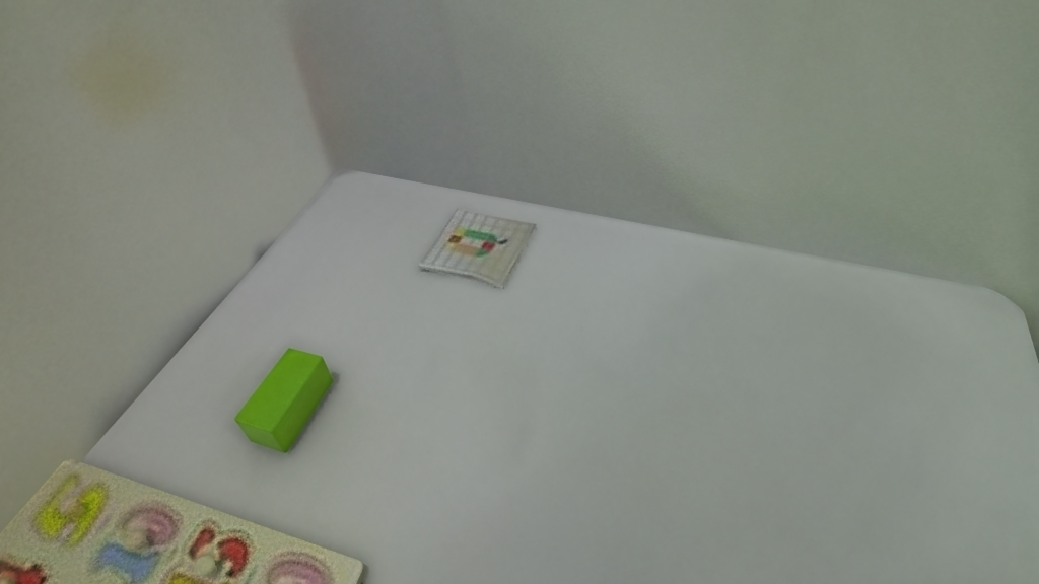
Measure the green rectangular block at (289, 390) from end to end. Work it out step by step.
True size: about 6.9 cm
Endpoints: (255, 443), (313, 354)
Apparent size = sqrt((313 - 255)^2 + (443 - 354)^2) = 106 px
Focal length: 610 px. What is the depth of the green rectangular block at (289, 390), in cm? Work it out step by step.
Depth = focal length * true size / apparent size = 610 * 6.9 / 106 = 39.7 cm
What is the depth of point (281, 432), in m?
0.396
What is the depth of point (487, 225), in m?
0.556
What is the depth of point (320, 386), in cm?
42.9
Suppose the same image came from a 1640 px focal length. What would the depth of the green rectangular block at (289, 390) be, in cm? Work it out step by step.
Depth = focal length * true size / apparent size = 1640 * 6.9 / 106 = 106.8 cm
